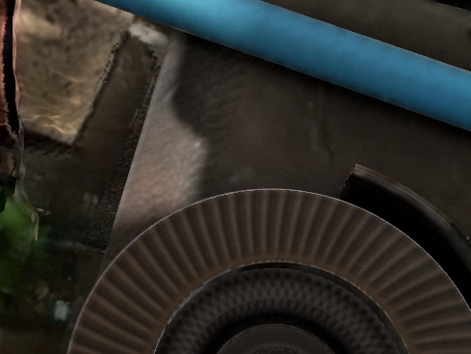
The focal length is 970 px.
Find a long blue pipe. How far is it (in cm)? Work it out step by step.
Pixel: (315, 58)
Edges: (281, 65), (299, 13)
Apparent size = sqrt((299 - 281)^2 + (65 - 13)^2) = 55 px
Physical size: about 2.0 cm
Distance = focal length * physical size / apparent size = 970 * 2.0 / 55 = 35.3 cm
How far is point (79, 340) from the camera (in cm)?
25.7
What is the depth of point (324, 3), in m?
0.386
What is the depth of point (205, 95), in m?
0.376
